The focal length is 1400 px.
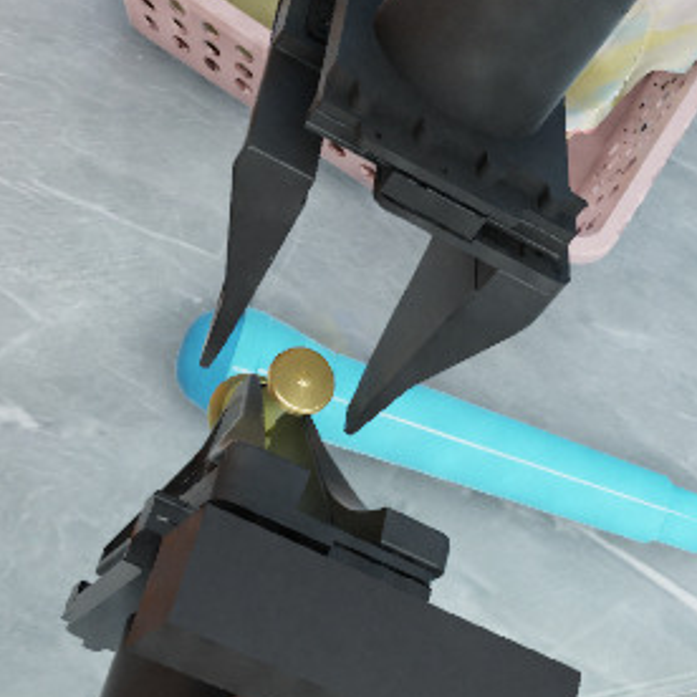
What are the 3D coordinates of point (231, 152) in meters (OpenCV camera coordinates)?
(-0.053, -0.089, 0.638)

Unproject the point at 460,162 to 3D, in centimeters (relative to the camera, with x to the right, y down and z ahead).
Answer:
(3.0, -5.0, 37.7)

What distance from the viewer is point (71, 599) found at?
15.49 inches

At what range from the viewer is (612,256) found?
66.4 centimetres

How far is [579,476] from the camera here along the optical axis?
1.898 feet

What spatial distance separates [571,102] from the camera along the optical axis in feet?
2.10

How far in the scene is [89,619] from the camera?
0.37 m

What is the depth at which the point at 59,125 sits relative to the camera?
624 mm

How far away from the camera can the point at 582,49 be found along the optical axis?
1.213ft

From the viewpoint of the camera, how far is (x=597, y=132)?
0.69m

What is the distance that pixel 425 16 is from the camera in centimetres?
37.0

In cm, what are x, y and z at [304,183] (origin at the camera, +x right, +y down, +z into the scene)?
(-1.2, -4.4, 37.0)
